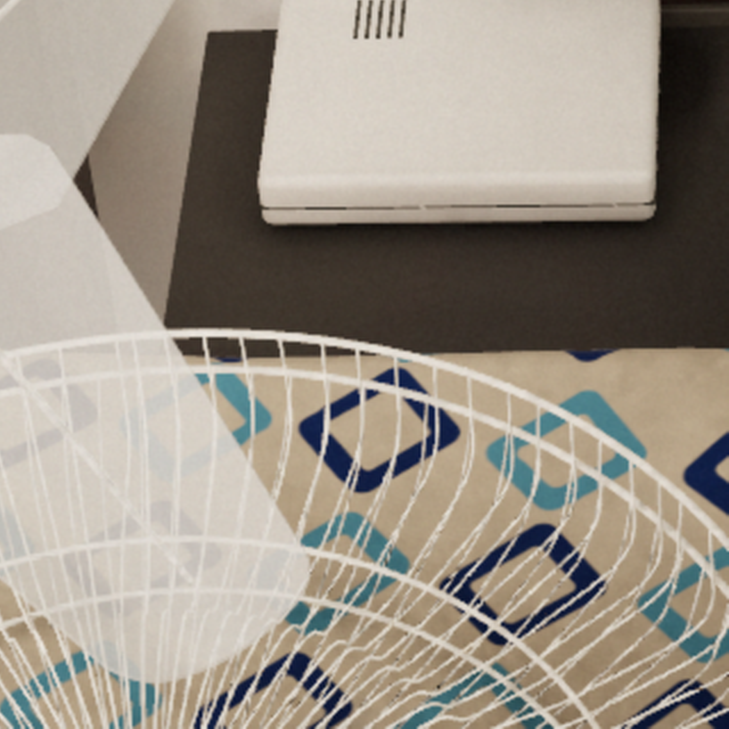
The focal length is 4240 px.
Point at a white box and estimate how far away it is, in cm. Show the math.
Location: (566, 96)
Edges: (268, 108), (657, 103)
Size in pixels = √((657 - 268)² + (108 - 103)²) = 389 px
Physical size ≈ 16.7 cm
Depth = focal length × physical size / size in pixels = 4240 × 16.7 / 389 = 182.0 cm
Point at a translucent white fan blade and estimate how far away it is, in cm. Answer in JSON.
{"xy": [17, 14], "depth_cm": 124.8}
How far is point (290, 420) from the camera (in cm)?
153.7
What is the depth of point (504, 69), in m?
1.84
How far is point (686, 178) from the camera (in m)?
1.82
